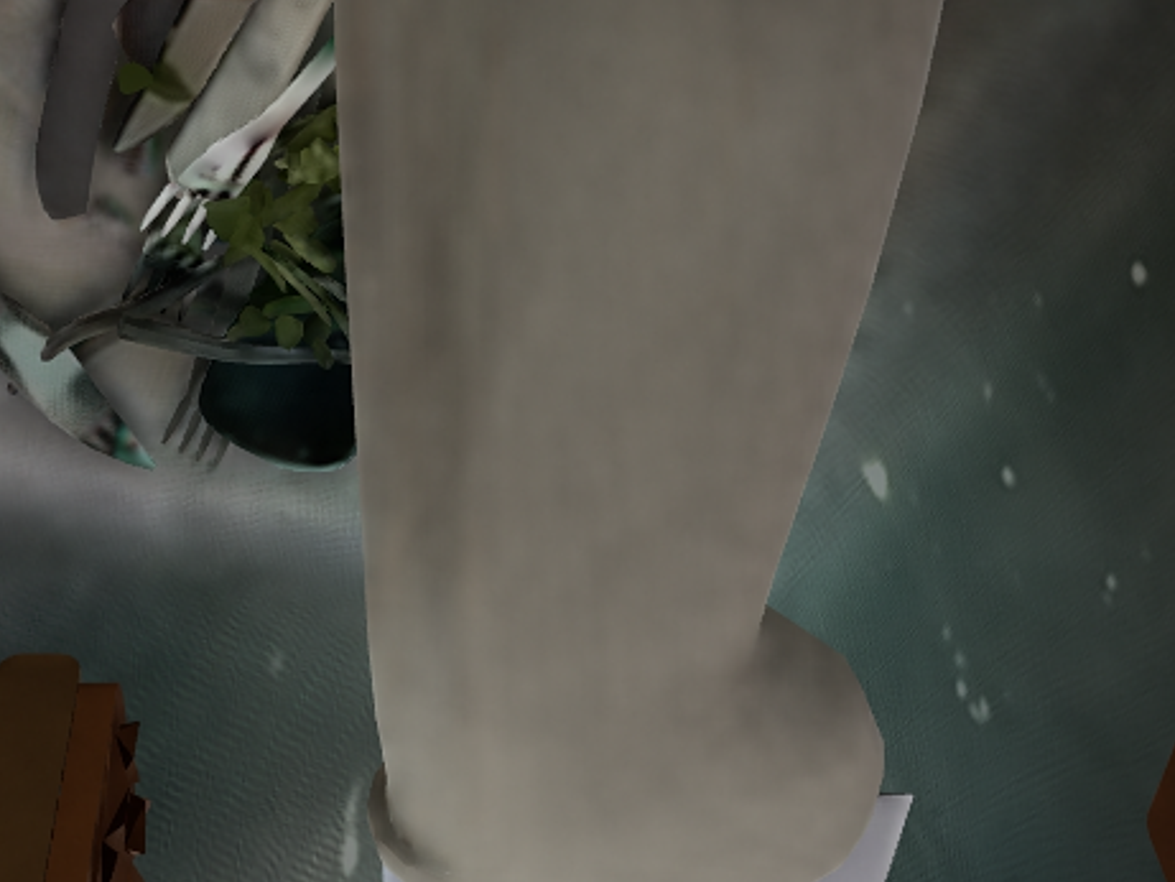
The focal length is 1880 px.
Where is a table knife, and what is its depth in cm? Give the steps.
Position in the image: (223, 98)
Opposite edges: (239, 30), (297, 66)
Size in the image = sqrt((297 - 239)**2 + (66 - 30)**2) = 68 px
Physical size ~ 1.8 cm
Distance = focal length * physical size / size in the image = 1880 * 1.8 / 68 = 49.8 cm
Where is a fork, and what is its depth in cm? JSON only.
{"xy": [220, 179], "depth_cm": 51.0}
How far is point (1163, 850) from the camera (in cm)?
10.3
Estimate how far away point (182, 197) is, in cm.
51.2
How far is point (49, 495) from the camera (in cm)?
58.3
